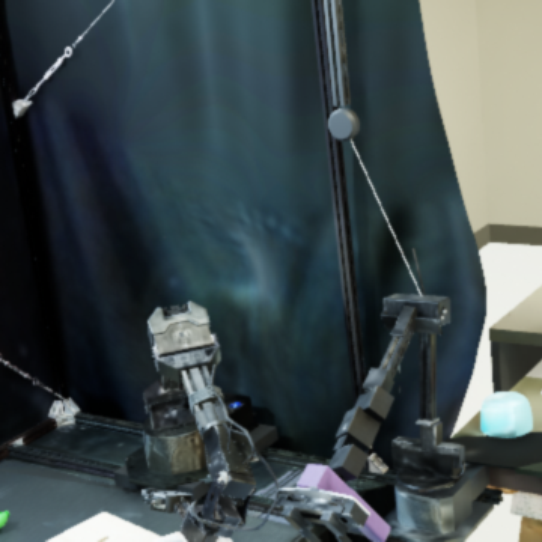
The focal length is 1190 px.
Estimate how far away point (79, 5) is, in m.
2.209
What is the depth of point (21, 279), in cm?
243.2
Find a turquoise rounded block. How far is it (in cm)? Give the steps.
Position in the image: (496, 413)
Endpoints: (480, 414), (531, 414)
Apparent size = 531 - 480 = 51 px
Actual size ~ 9.0 cm
Distance = focal length * actual size / apparent size = 1190 * 9.0 / 51 = 210.0 cm
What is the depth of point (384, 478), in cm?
214.8
